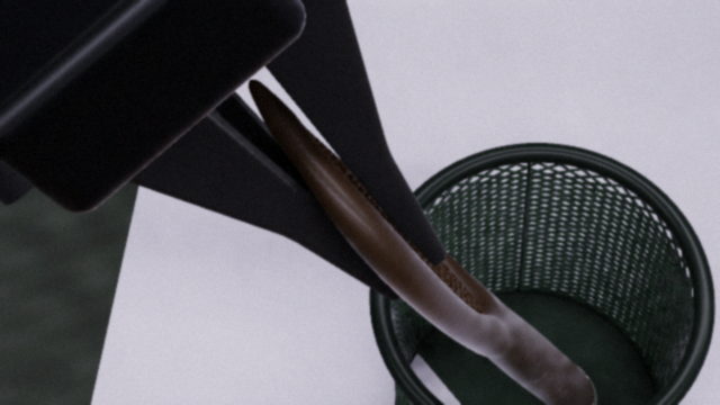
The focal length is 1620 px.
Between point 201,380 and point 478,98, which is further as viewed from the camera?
point 478,98

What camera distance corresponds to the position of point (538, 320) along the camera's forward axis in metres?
0.525

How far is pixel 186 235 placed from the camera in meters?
0.544

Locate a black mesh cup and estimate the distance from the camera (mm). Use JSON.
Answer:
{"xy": [630, 366], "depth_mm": 517}

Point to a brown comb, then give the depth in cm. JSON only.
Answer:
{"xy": [458, 302], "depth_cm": 32.6}

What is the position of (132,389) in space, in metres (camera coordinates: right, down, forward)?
(-0.073, 0.060, 0.519)

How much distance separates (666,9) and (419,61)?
90 millimetres

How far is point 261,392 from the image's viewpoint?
1.698 feet

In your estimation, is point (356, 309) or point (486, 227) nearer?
point (486, 227)

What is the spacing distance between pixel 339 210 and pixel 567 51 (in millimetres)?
288

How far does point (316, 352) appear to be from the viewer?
523 millimetres

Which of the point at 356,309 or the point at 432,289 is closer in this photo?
the point at 432,289

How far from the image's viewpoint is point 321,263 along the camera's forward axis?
0.537 m

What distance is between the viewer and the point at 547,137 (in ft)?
1.824

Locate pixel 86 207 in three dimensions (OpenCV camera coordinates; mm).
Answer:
(-36, 1, 213)

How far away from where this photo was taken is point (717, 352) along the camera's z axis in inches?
20.42

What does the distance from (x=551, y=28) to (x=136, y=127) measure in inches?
15.09

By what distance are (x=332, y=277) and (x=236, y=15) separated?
33.5cm

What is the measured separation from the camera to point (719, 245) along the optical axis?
53.5 cm
